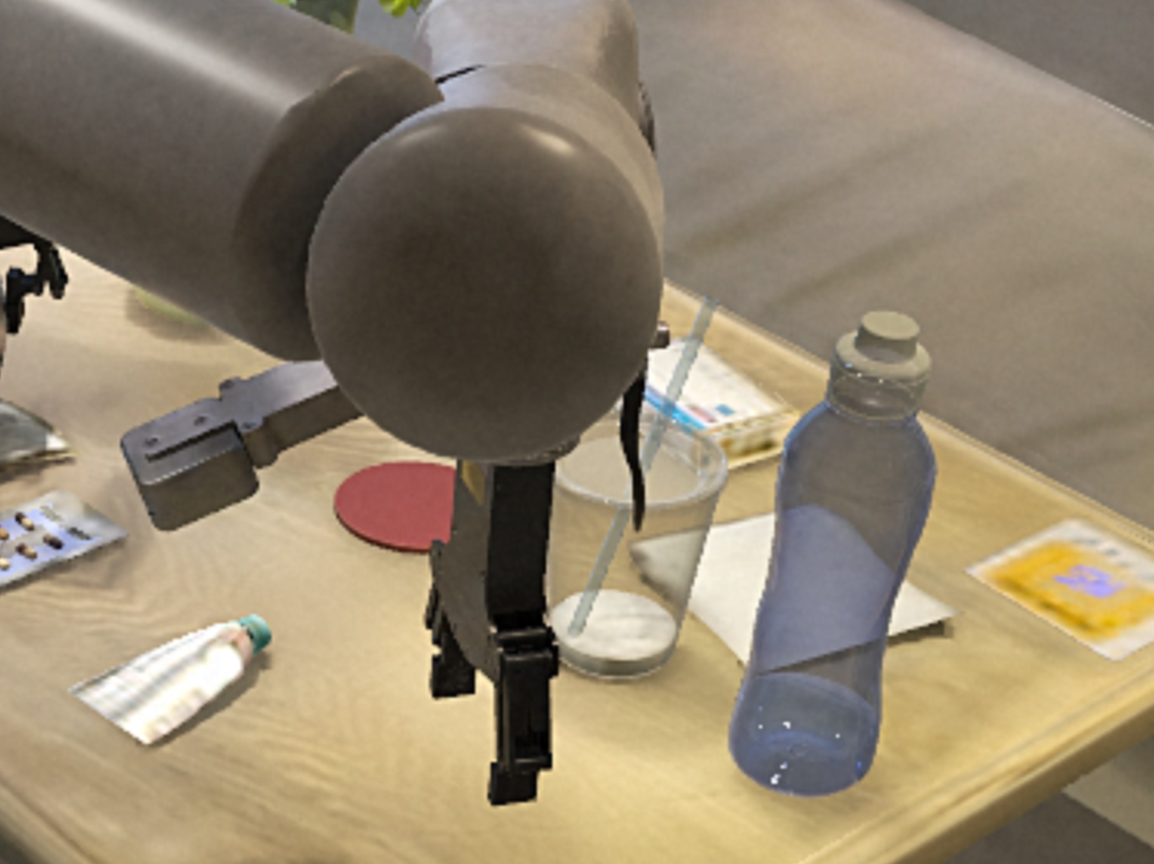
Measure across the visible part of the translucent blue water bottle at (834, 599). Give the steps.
Real size ≈ 5.7 cm
Endpoints: (765, 586), (891, 611)
Apparent size = √((891 − 765)² + (611 − 586)²) = 128 px
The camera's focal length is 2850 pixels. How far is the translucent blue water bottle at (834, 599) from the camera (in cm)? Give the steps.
Distance from the camera = focal length × real size / apparent size = 2850 × 5.7 / 128 = 126.9 cm
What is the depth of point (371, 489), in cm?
152.4
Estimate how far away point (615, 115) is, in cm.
76.5
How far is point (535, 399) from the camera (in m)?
0.69
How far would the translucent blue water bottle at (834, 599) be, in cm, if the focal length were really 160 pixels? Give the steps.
Distance from the camera = focal length × real size / apparent size = 160 × 5.7 / 128 = 7.1 cm
